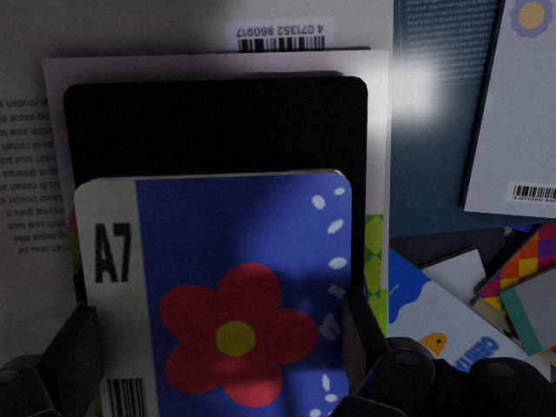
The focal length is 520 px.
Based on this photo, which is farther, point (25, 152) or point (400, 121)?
point (400, 121)

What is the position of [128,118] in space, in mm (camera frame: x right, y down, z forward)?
(-46, -28, 159)

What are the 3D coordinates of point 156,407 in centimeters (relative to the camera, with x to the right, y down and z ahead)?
(-3.7, 6.0, 15.6)

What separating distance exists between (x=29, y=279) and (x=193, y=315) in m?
0.089

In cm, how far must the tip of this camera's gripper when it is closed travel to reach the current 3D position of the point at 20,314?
9.5

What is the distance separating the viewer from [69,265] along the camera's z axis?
0.656 feet

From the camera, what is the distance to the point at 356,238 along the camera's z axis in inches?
6.84

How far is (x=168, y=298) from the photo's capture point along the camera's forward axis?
5.78 inches

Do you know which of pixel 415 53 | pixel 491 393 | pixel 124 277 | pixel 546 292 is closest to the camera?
pixel 491 393

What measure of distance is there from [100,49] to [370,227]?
0.114 metres

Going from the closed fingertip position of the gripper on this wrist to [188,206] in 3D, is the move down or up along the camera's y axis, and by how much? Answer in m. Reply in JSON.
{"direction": "up", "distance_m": 0.034}

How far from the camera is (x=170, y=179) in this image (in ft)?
0.451

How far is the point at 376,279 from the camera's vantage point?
0.194m

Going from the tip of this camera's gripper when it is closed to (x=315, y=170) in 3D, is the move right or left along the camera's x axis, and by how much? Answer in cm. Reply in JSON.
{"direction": "right", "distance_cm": 2.8}

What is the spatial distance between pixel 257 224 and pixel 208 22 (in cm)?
7.9

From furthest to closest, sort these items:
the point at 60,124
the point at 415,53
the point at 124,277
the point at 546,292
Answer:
the point at 546,292 > the point at 415,53 > the point at 60,124 > the point at 124,277

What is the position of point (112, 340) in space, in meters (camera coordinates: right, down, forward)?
(-0.048, 0.038, 0.149)

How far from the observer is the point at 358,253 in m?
0.175

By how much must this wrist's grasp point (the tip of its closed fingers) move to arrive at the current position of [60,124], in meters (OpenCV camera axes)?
(-0.056, -0.061, 0.007)

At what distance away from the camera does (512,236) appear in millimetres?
445

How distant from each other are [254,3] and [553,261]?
1.181 feet

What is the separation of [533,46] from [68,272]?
1.101ft

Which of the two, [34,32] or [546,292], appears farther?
[546,292]

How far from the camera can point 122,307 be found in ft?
0.481

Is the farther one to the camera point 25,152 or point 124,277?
point 25,152

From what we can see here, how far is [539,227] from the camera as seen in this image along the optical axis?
1.369ft

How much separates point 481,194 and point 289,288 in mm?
287
